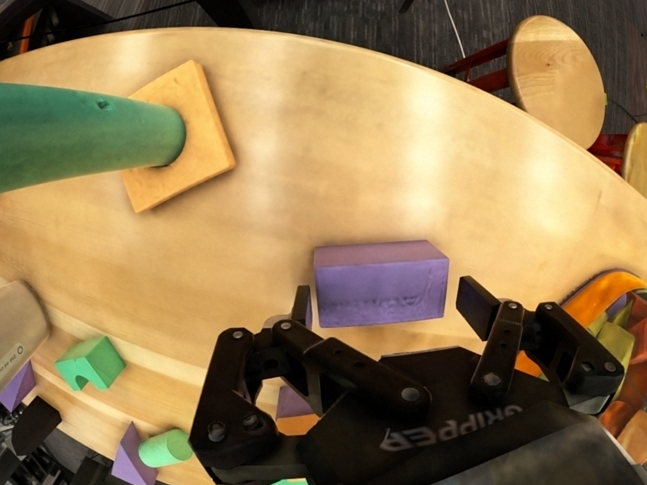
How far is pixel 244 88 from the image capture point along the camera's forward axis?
156mm

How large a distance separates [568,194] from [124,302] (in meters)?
0.380

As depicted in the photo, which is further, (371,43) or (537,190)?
(371,43)

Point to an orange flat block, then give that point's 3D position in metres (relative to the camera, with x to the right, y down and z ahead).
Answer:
(200, 109), at (-0.072, -0.077, 0.145)

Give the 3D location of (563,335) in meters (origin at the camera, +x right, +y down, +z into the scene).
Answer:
(0.097, 0.038, 0.083)

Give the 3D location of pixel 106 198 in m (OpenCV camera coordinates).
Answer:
(-0.166, -0.033, 0.175)

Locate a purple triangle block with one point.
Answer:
(130, 468)

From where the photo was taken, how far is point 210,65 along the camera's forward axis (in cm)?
15.0

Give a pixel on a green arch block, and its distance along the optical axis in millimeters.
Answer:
(104,366), 195 millimeters

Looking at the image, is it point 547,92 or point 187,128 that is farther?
point 547,92

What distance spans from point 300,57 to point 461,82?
0.105 meters

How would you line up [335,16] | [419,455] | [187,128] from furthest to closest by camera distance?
[335,16] > [187,128] > [419,455]

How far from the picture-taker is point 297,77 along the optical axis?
0.506ft

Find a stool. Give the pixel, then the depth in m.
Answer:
(546, 67), 0.393 m

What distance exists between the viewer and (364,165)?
0.171 meters

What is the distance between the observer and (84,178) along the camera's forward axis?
0.170 m

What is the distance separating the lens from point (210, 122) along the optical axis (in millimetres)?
147

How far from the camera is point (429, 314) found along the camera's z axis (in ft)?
0.521

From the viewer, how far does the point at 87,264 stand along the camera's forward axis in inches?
7.52

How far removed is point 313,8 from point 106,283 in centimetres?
123.8

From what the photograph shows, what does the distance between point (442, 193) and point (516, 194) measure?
0.062m
